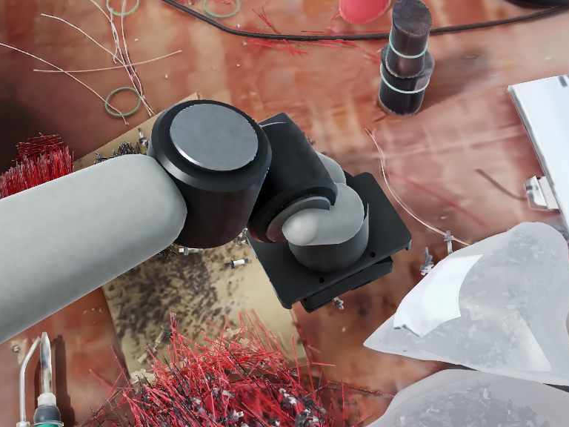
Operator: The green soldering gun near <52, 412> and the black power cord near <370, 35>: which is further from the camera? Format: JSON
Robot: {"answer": "black power cord"}
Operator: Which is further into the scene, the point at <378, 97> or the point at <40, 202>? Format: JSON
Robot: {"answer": "point at <378, 97>"}
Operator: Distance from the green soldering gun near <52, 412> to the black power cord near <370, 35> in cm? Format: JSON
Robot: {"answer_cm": 44.1}
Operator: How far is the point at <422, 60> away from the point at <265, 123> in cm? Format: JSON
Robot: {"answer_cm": 15.3}
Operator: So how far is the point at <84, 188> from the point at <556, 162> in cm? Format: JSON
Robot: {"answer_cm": 45.9}
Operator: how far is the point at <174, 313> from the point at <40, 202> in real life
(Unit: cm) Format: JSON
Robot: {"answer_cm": 31.0}
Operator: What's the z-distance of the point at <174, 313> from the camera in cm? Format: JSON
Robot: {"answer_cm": 68.3}
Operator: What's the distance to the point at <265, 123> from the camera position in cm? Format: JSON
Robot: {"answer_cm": 63.8}
